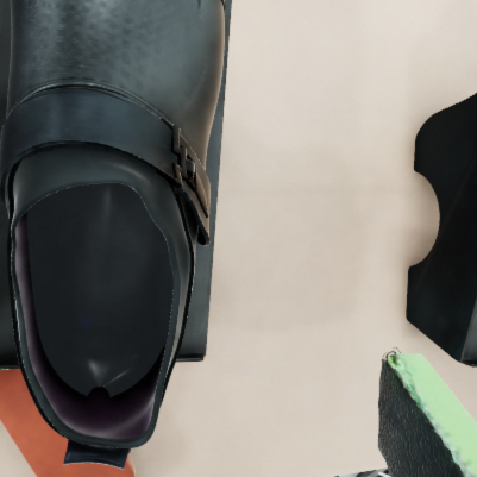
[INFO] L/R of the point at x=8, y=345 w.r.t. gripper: left
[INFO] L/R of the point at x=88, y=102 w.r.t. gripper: left
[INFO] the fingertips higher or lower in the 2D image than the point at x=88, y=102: lower
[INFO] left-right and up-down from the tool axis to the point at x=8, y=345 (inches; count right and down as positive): [-4.3, 2.8]
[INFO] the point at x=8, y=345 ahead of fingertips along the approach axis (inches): 5.1
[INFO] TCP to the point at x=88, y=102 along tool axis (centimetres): 5.2
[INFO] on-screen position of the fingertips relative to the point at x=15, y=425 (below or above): above
